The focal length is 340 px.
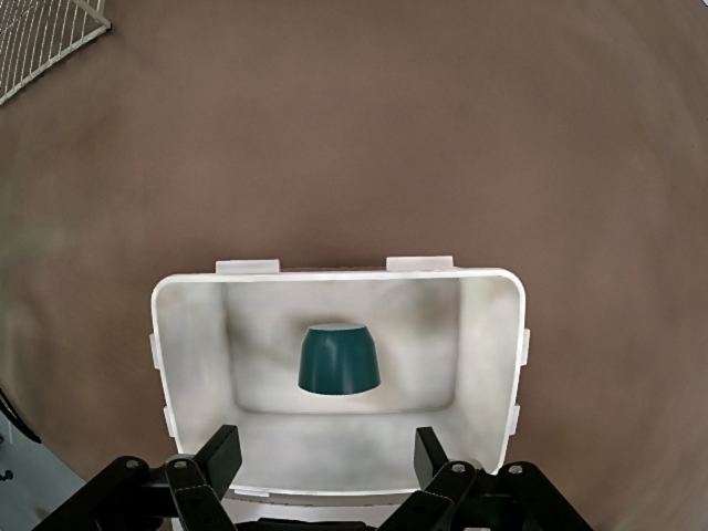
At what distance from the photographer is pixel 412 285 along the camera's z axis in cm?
28.3

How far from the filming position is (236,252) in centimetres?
28.2

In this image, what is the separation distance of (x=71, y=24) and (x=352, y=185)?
438mm

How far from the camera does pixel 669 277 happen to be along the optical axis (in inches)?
11.33

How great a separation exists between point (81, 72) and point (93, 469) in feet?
1.617

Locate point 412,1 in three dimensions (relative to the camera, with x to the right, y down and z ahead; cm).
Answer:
(5.6, -25.6, 26.2)

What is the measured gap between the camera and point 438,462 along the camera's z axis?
10.3 cm

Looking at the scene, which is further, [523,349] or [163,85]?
[163,85]

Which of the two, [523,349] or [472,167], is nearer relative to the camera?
[523,349]

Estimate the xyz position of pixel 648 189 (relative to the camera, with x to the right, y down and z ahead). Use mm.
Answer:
(330, -85, 279)

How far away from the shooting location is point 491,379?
213mm

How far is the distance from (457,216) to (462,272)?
0.116m

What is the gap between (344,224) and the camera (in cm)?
28.0

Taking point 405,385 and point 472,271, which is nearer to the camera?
point 472,271

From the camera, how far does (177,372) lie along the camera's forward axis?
0.197m

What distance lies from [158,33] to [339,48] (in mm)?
197

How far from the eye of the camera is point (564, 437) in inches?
11.84

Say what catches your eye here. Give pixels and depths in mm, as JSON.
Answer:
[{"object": "white wire rack", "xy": [28, 79], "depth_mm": 252}, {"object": "teal cup", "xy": [328, 367], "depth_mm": 228}]
